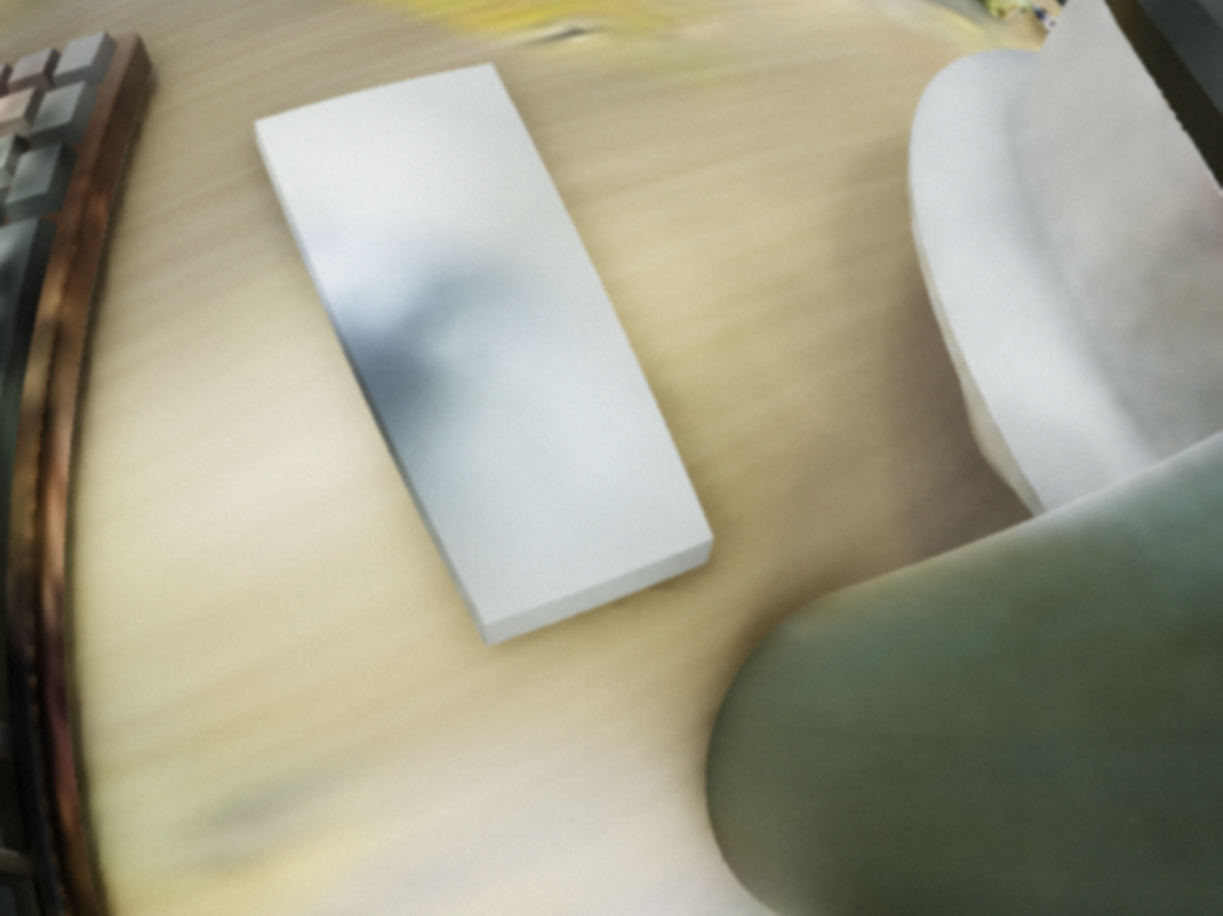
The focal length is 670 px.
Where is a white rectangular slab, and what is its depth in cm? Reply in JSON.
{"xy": [489, 321], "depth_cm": 13.4}
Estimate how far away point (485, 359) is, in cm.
13.1
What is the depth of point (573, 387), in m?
0.130
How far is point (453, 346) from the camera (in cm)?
13.2
